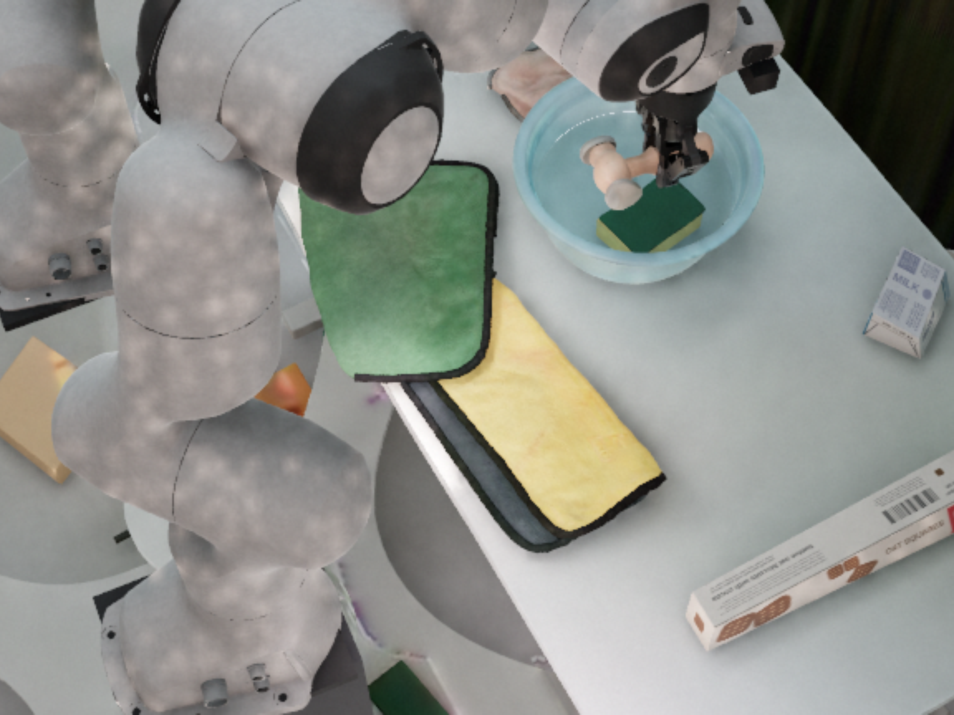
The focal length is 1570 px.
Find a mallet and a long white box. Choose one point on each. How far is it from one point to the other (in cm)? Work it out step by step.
Mallet: pixel (597, 151), depth: about 153.0 cm
Long white box: pixel (785, 576), depth: about 142.8 cm
Offset across the image: about 43.1 cm
Depth offset = 153.0 - 142.8 = 10.2 cm
Straight-line distance = sqrt(offset across the image^2 + depth offset^2) = sqrt(43.1^2 + 10.2^2) = 44.3 cm
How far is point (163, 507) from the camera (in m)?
1.155
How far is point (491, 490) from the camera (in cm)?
152.2
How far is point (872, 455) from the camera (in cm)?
154.0
